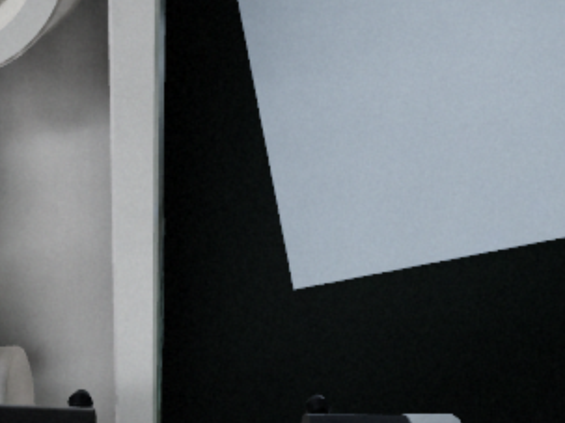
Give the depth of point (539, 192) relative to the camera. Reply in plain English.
From the look of it, point (539, 192) is 0.140 meters from the camera.
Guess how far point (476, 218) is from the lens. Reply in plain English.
Measured from the camera, point (476, 218) is 0.140 meters away.
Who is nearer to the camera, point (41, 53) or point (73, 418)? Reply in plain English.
Depth-wise, of point (41, 53) and point (73, 418), the nearer is point (73, 418).
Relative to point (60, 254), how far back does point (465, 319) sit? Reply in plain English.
The difference in camera distance, point (465, 319) minus point (60, 254), is 0.022 meters.
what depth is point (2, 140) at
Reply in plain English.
From where the picture was taken, point (2, 140) is about 0.118 meters away.
